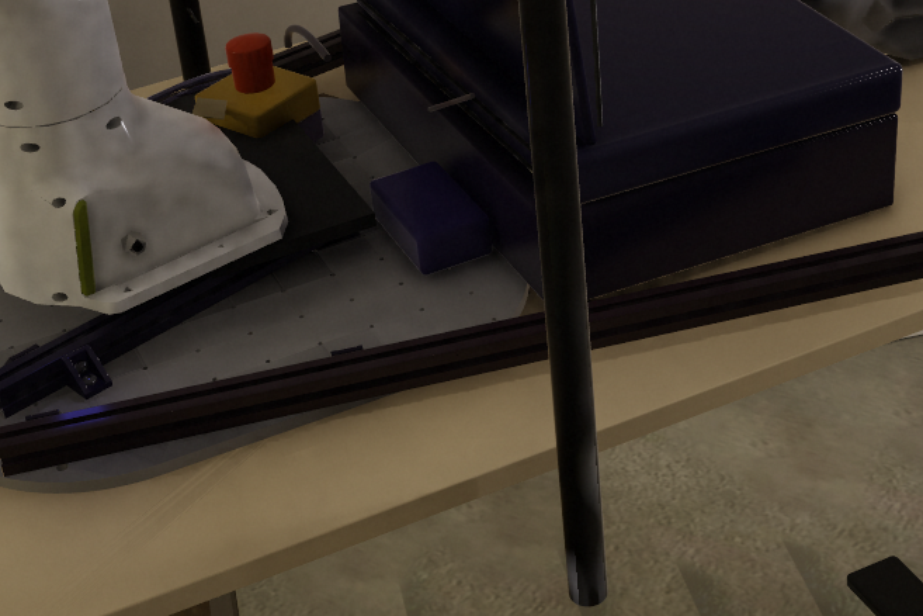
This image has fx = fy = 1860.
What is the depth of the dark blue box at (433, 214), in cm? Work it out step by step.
Actual span ≈ 6.6 cm
Edge pixels: (398, 244), (463, 190)
Span in pixels = √((463 - 398)² + (244 - 190)²) = 85 px
Depth = focal length × actual span / span in pixels = 1860 × 6.6 / 85 = 144.4 cm
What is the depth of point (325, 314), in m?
1.384
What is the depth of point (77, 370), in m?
1.328
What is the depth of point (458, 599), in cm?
252.4
